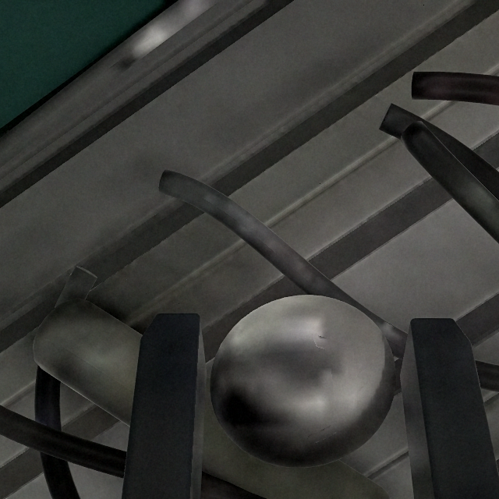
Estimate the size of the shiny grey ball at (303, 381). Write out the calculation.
Physical size ≈ 3.1 cm
Opposite edges: (209, 381), (395, 381)
Apparent size = 395 - 209 = 186 px
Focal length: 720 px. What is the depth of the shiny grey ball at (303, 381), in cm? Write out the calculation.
Depth = focal length * physical size / apparent size = 720 * 3.1 / 186 = 12.0 cm
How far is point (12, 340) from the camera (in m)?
0.184
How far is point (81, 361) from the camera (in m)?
0.152
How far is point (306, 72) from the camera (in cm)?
16.8
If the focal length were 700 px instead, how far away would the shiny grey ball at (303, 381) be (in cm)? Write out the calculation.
Depth = focal length * physical size / apparent size = 700 * 3.1 / 186 = 11.7 cm
